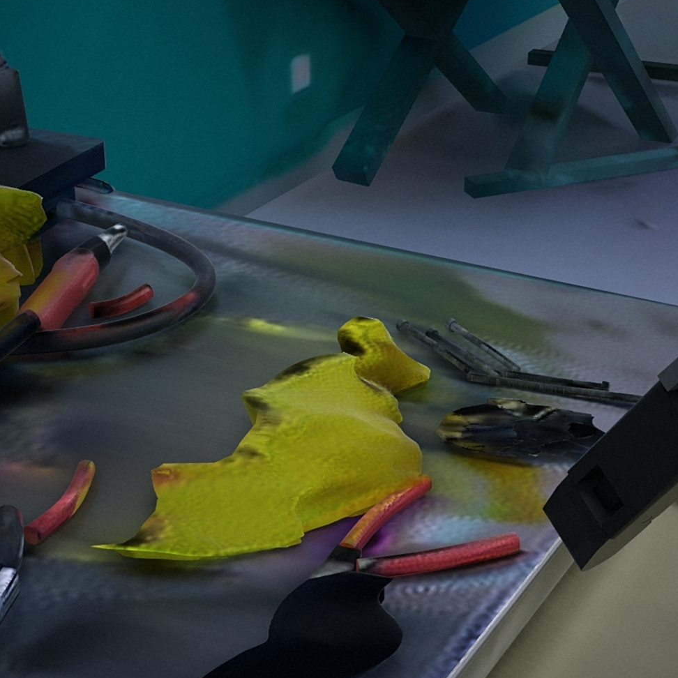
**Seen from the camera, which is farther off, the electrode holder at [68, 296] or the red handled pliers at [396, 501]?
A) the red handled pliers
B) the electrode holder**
B) the electrode holder

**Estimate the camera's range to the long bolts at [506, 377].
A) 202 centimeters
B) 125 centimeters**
B) 125 centimeters

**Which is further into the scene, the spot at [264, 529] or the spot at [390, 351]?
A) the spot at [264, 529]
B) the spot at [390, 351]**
B) the spot at [390, 351]

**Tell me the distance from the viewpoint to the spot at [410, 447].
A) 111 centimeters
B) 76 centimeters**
A) 111 centimeters

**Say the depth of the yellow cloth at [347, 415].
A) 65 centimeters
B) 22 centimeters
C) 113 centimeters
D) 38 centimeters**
C) 113 centimeters

